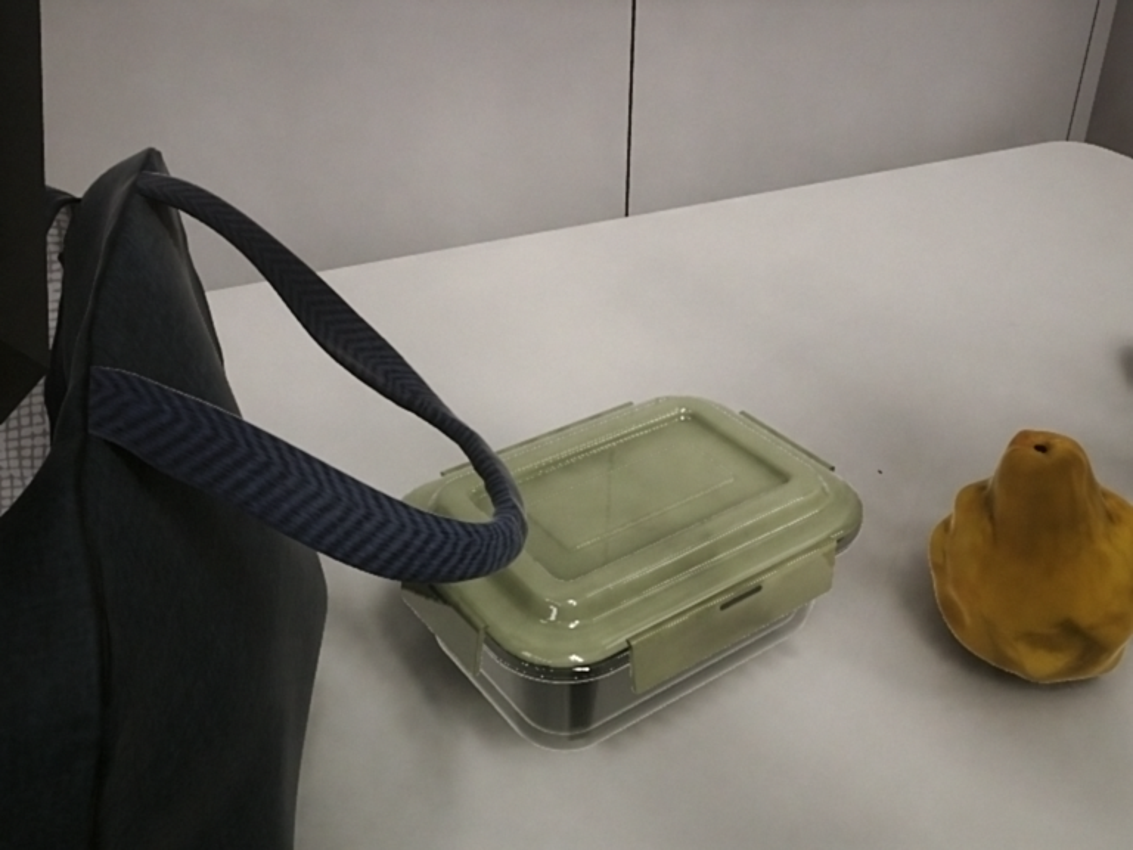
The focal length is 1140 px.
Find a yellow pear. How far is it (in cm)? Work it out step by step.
Position in the image: (1002, 542)
Endpoints: (1030, 429), (1030, 680)
Size in pixels = 680 − 429 = 251 px
Physical size ≈ 8.3 cm
Depth = focal length × physical size ÷ size in pixels = 1140 × 8.3 ÷ 251 = 37.7 cm
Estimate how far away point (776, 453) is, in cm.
38.7
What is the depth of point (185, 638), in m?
0.196
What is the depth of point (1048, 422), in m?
0.526
